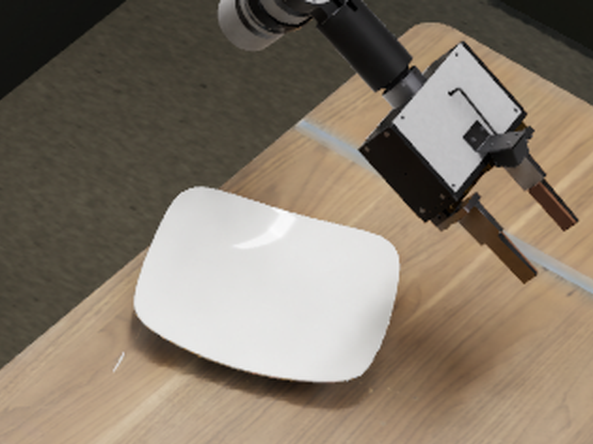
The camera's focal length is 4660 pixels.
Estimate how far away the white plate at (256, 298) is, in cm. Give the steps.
Physical size ≈ 21.1 cm
Edges: (147, 257), (387, 324)
Apparent size = sqrt((387 - 147)^2 + (324 - 257)^2) = 249 px
Depth = focal length * physical size / apparent size = 4660 * 21.1 / 249 = 394.9 cm
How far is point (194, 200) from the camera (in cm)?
398.5
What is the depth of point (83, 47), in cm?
553.7
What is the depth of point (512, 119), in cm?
386.8
